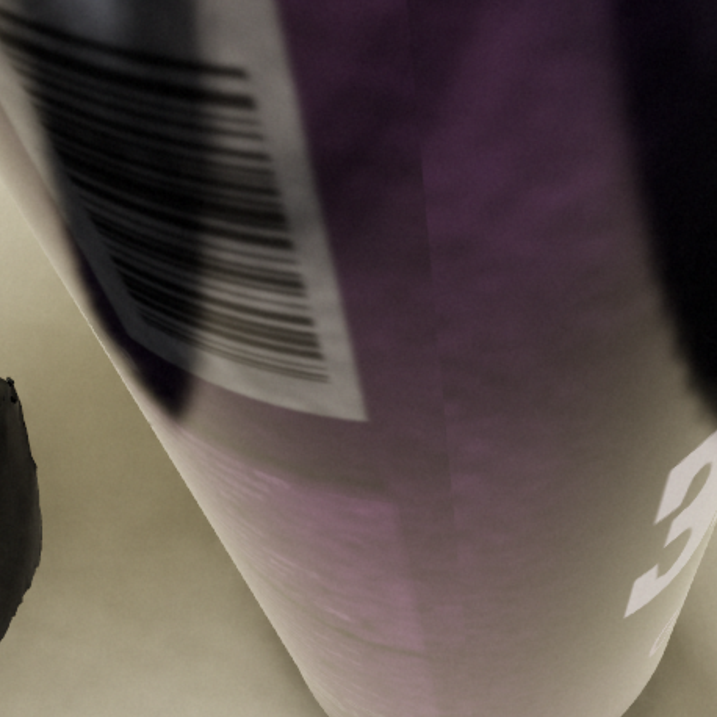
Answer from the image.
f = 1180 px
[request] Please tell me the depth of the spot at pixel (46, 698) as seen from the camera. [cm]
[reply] Around 17.5 cm.
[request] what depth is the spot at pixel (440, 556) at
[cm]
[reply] Around 8.1 cm.
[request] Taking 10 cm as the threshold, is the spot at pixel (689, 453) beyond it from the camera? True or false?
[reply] False.
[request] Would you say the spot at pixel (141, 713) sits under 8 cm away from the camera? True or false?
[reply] False.
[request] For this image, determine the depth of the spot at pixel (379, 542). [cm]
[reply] Around 8.0 cm.
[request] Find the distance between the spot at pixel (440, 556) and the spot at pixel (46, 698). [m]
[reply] Around 0.112 m.
